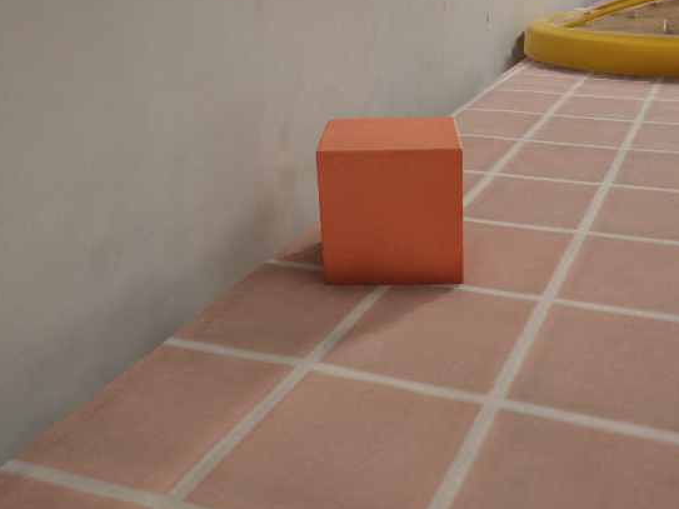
Quick one: depth of the orange cube at pixel (419, 209)? -> 195mm.
Which is the more distant of the point at (499, 11) and the point at (50, 160)? -> The point at (499, 11).
Compute the depth of the point at (206, 398) in camera coordinates. -> 157mm.
So how far away from us is the point at (251, 490) in this picture? -> 130mm.
